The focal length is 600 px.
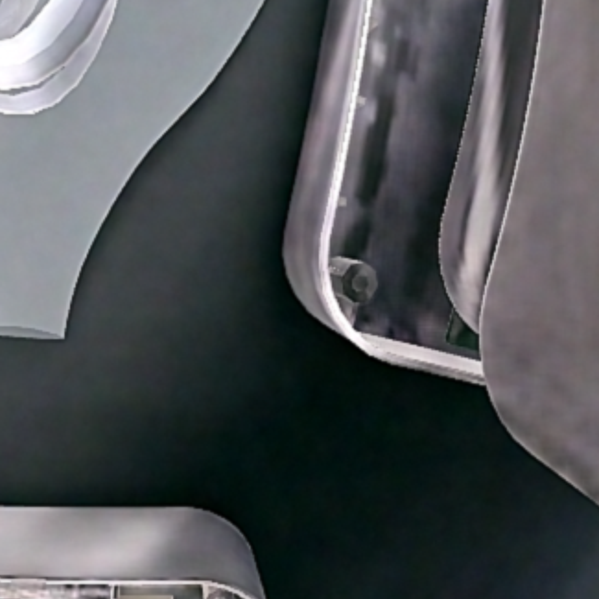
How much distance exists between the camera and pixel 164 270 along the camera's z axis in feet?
0.34

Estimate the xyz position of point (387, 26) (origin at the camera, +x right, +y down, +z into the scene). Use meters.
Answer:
(0.017, -0.047, 0.098)

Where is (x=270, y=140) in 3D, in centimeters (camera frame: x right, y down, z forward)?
(-0.4, -2.8, 10.5)

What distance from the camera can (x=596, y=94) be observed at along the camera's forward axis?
0.04 m

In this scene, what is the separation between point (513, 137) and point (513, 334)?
0.03 meters

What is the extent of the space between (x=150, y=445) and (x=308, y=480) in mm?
32

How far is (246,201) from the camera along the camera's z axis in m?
0.10

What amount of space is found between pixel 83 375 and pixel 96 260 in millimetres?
21

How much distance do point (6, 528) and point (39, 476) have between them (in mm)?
14

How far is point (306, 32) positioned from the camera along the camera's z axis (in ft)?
0.34

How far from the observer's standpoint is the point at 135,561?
85mm

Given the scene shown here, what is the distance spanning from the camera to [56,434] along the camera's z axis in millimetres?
102

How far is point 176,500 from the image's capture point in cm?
10.9

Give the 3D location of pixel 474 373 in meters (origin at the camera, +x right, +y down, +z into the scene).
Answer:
(0.027, 0.011, 0.090)

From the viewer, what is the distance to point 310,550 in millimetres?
118

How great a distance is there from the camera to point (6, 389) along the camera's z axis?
98mm

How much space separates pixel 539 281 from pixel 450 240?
0.04 metres
